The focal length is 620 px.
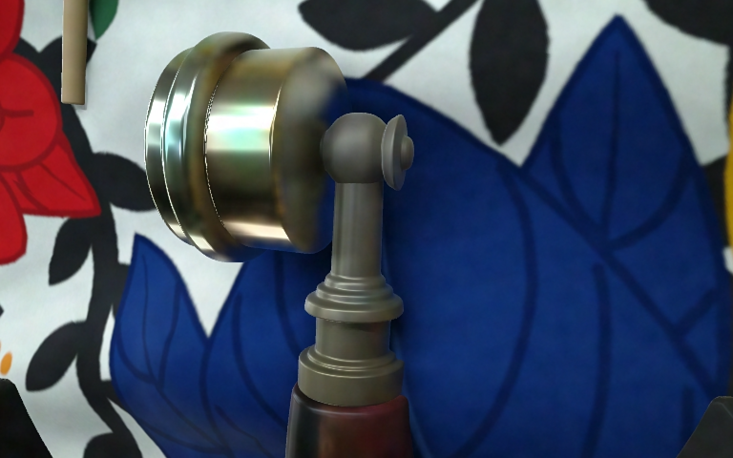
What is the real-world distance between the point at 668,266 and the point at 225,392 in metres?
0.122

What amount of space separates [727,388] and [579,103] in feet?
0.242

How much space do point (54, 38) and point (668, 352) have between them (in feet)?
0.724

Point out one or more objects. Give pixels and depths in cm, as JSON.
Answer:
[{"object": "wooden stick", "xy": [76, 19], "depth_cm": 21.0}]

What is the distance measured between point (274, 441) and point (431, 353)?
5.7 cm

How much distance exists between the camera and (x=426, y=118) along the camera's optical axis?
168 millimetres

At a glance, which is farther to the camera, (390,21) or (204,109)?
(390,21)

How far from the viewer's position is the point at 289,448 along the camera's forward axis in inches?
6.10

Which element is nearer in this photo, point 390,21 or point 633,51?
point 633,51

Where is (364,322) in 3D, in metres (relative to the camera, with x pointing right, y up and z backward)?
(-0.001, -0.022, -0.145)

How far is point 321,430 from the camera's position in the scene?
0.146 metres

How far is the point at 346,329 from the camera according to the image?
0.148m

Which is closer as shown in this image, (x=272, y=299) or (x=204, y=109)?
(x=204, y=109)

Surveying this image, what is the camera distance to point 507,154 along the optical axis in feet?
0.533

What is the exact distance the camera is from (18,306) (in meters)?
0.241

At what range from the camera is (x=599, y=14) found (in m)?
0.147

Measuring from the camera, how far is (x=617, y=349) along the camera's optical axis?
0.147m

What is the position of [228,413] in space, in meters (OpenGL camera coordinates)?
(-0.040, -0.053, -0.179)
